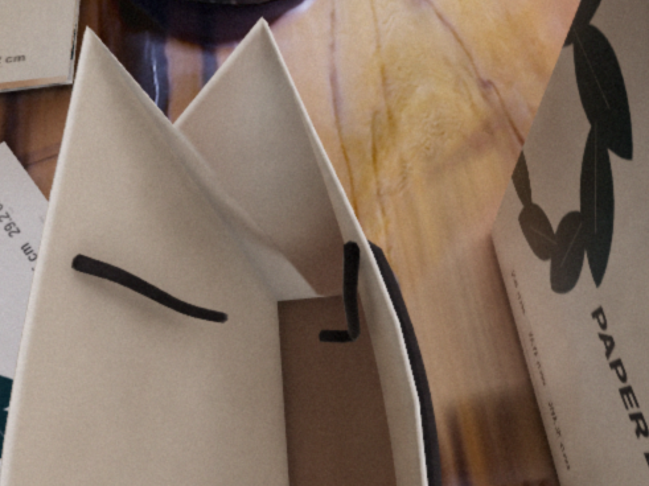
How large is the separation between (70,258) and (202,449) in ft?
0.386

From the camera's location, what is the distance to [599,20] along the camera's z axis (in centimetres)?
19.4

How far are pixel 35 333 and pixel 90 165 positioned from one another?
54 mm

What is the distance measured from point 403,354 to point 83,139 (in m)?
0.115

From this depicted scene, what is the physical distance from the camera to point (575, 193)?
0.234 m

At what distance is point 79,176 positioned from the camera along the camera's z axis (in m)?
0.169

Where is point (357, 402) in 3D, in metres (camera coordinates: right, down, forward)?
(0.030, 0.125, 0.402)

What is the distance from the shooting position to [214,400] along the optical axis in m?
0.262

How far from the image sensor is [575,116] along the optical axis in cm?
22.6

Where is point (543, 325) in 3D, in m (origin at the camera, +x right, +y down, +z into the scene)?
(0.148, 0.055, 0.319)

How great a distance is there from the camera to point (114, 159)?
189 mm

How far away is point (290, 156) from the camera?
8.75 inches

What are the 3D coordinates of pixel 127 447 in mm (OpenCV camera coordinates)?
(-60, 67, 182)

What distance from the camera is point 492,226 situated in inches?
16.66

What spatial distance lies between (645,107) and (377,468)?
1.034ft

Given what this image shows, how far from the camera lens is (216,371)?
0.882 feet
